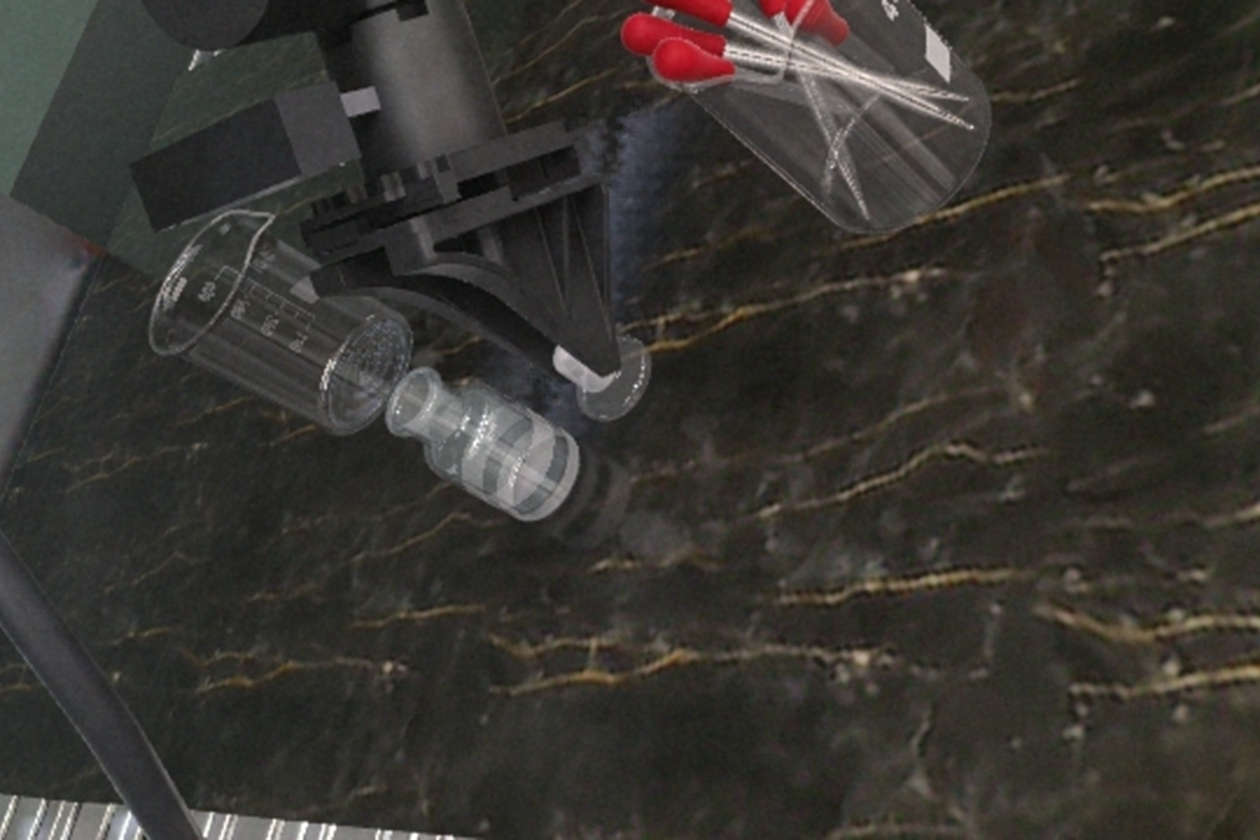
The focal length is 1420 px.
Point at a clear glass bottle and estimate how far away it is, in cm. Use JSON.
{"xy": [502, 463], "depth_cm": 59.2}
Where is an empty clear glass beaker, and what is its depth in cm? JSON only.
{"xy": [215, 306], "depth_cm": 76.0}
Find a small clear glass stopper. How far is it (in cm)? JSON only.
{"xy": [589, 386], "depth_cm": 58.1}
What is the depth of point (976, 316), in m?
0.503
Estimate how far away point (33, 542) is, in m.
1.008
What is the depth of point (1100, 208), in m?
0.486
